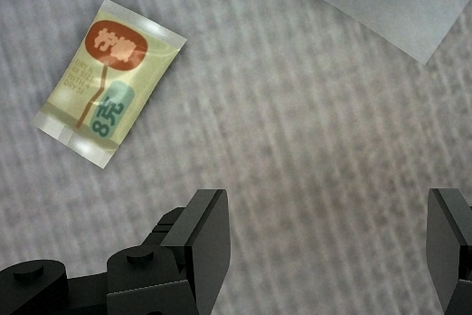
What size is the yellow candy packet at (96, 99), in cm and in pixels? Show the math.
Physical span: about 6.5 cm
Endpoints: (68, 146), (146, 18)
Apparent span = sqrt((146 - 68)^2 + (146 - 18)^2) = 150 px
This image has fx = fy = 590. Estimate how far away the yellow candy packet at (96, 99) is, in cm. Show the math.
Depth = focal length * physical span / apparent span = 590 * 6.5 / 150 = 25.6 cm
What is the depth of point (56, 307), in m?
0.104
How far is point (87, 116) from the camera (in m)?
0.252
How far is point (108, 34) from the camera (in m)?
0.250
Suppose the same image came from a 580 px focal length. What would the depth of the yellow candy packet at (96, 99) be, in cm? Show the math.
Depth = focal length * physical span / apparent span = 580 * 6.5 / 150 = 25.1 cm
